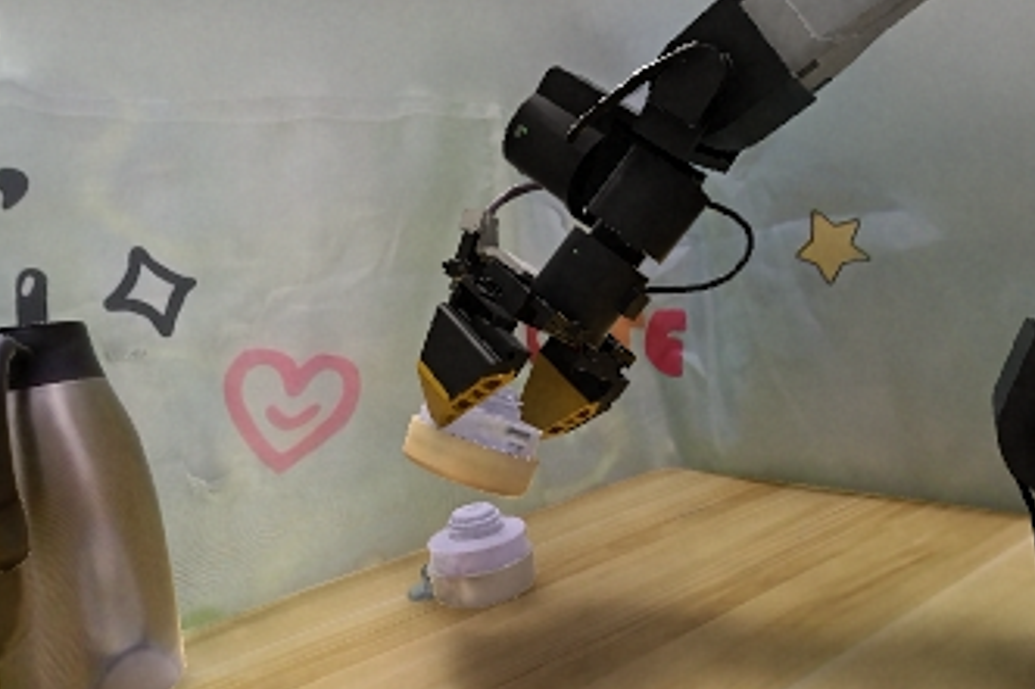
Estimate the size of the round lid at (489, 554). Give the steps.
True size ≈ 8.2 cm
Edges: (430, 554), (535, 554)
Apparent size = 535 − 430 = 105 px
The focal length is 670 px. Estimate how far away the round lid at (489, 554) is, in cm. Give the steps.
Distance = focal length × true size ÷ apparent size = 670 × 8.2 ÷ 105 = 52.3 cm
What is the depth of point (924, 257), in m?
0.497
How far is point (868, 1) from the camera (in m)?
0.310
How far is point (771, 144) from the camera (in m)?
0.586
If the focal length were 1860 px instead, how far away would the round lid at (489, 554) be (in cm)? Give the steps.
Distance = focal length × true size ÷ apparent size = 1860 × 8.2 ÷ 105 = 145.3 cm
